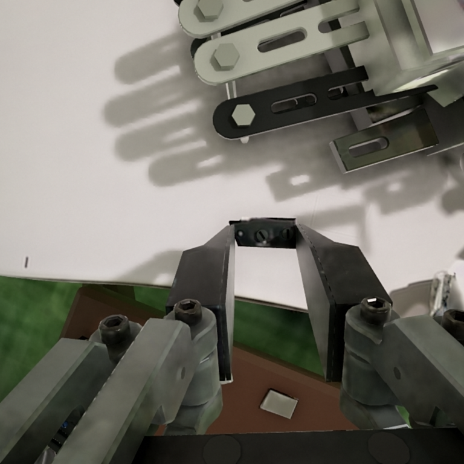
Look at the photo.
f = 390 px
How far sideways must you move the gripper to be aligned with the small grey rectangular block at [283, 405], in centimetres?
Probably 2.3 centimeters to the right.
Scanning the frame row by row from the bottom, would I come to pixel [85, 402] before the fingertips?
Yes.
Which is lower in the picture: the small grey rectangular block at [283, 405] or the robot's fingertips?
The small grey rectangular block at [283, 405] is lower in the picture.
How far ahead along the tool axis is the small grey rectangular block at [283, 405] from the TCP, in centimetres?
8.2 centimeters forward.
